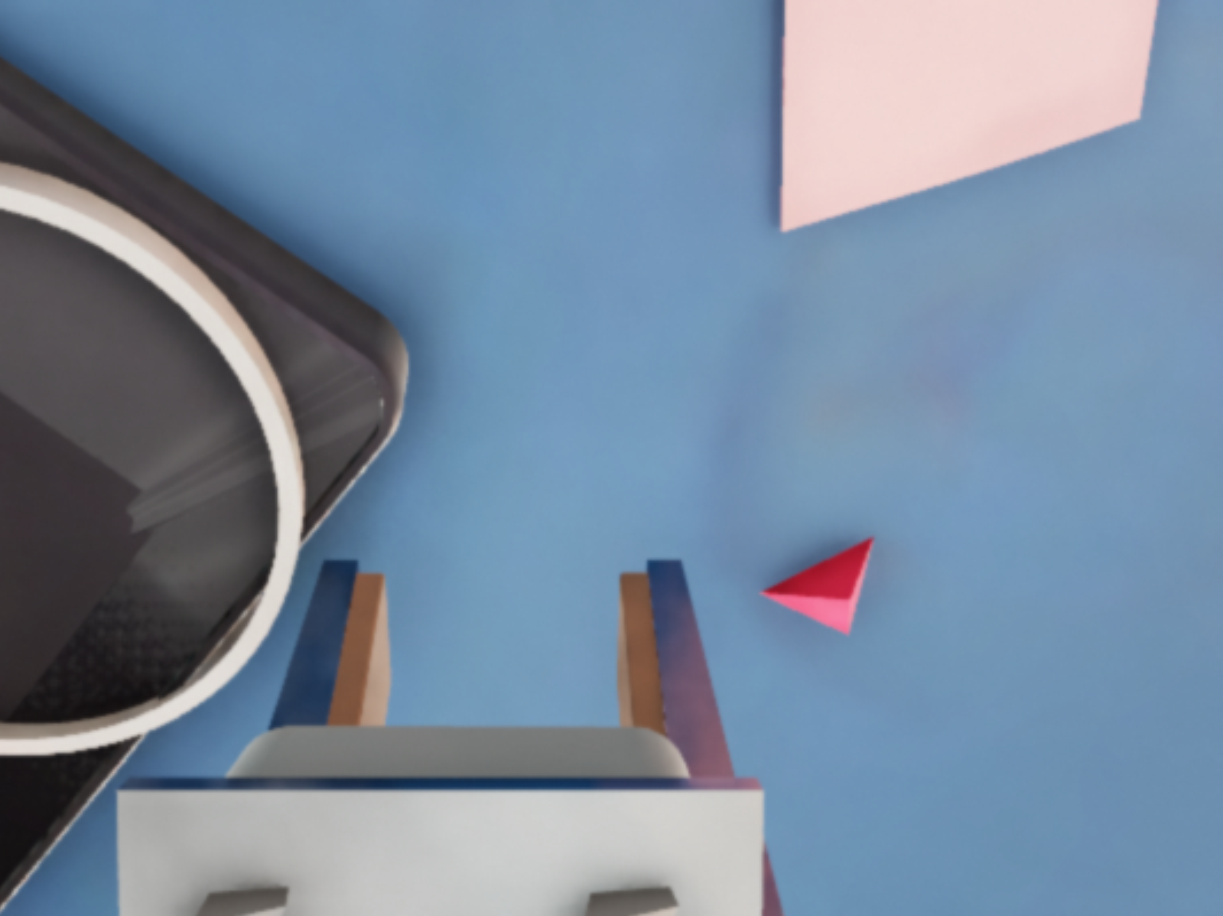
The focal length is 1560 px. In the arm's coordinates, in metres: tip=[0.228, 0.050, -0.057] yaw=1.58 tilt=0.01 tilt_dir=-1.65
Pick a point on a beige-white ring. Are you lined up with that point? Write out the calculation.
Beige-white ring: pixel (200, 297)
Spot straight below the gripper: (511, 447)
Offset right in the image ≈ -0.036 m
Offset up in the image ≈ 0.029 m
Image right, in the arm's axes = (cos(yaw), sin(yaw)) = (cos(1.58), sin(1.58)) = (-0.009, 1.000)
Image up, in the arm's axes = (-sin(yaw), cos(yaw)) = (-1.000, -0.009)
Move = offset right × image right + offset up × image up = -0.036 × (-0.009, 1.000) + 0.029 × (-1.000, -0.009) = (-0.029, -0.036) m
New position = tip + move = (0.228, 0.050) + (-0.029, -0.036) = (0.199, 0.014) m
Length of the move = √((-0.029)² + (-0.036)²) = 0.046 m
Lined up (within 0.02 m)? 0.046 ≥ 0.02, so no
